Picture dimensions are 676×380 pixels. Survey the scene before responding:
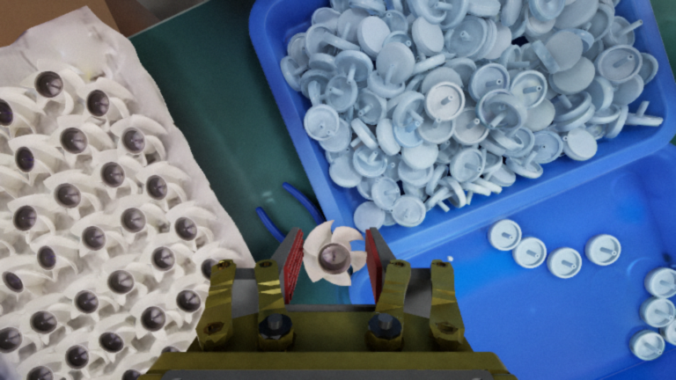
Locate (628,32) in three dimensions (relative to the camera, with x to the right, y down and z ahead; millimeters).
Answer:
(261, -142, 243)

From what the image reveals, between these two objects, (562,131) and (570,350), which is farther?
(570,350)

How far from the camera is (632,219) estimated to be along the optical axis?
0.276 meters

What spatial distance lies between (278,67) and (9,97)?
0.229 meters

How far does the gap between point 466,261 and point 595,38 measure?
22.9 centimetres

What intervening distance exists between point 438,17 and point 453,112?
7.9 centimetres

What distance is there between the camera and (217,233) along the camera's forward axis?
0.255 metres

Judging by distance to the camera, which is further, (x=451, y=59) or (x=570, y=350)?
(x=570, y=350)

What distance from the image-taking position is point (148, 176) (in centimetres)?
24.2

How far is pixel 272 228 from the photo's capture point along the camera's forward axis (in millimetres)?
273

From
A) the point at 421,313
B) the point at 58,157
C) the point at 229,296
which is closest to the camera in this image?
the point at 229,296

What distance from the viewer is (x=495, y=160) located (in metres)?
0.254

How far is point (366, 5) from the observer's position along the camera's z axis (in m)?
0.218

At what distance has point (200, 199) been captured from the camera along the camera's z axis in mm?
250

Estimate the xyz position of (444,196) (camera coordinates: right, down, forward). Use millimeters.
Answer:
(99, 6, 254)

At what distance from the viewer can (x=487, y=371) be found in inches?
2.61

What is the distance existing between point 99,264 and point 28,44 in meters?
0.206
